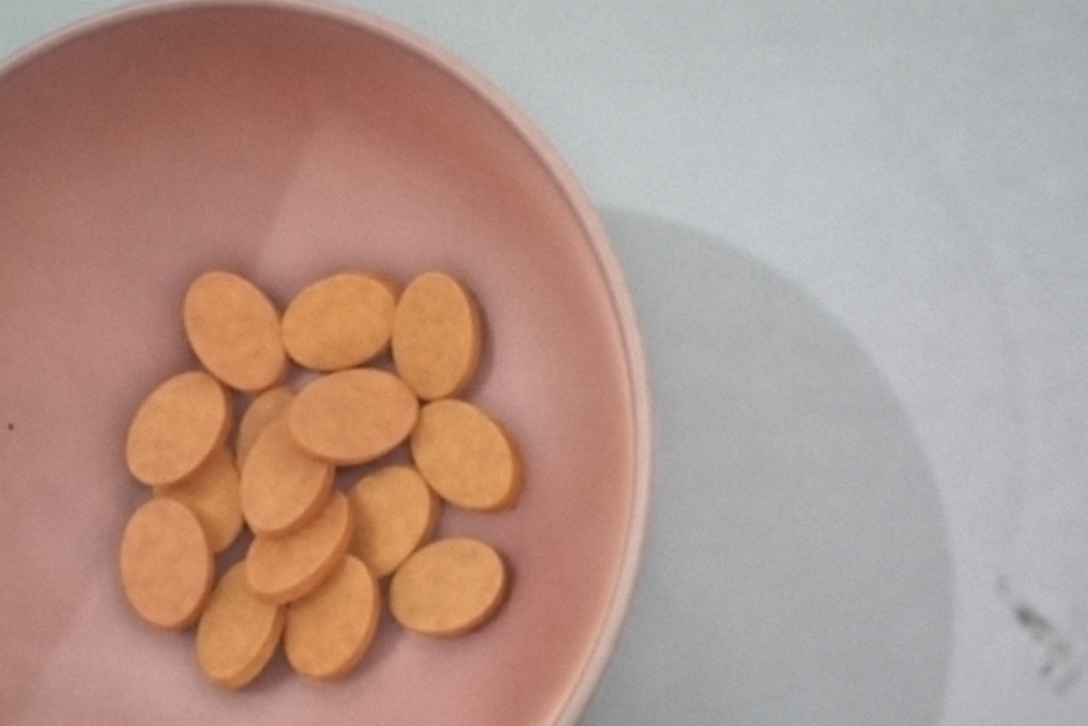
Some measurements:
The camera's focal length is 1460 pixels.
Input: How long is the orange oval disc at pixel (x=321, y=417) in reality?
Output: 0.9 in
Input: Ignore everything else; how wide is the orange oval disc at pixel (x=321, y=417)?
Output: 0.6 in
